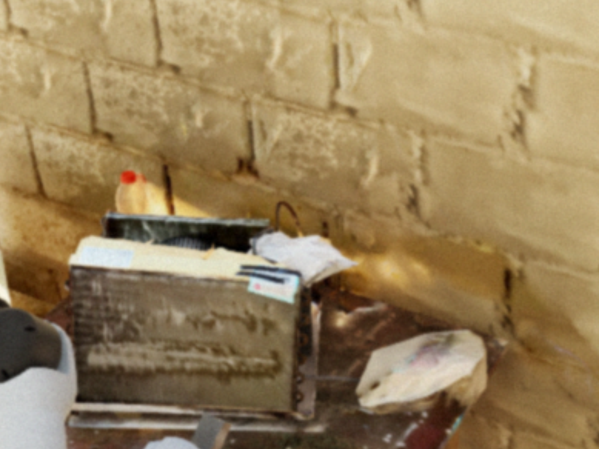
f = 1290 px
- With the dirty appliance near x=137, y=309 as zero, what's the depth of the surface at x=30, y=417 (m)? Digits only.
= -0.61
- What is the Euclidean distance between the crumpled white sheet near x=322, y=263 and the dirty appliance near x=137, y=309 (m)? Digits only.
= 0.33
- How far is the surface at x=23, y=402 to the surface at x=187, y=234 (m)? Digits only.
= 0.92
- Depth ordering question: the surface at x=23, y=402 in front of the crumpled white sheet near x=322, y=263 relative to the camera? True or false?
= true
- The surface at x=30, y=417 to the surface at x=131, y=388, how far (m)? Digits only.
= 0.70
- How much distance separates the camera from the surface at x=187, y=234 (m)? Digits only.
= 2.50
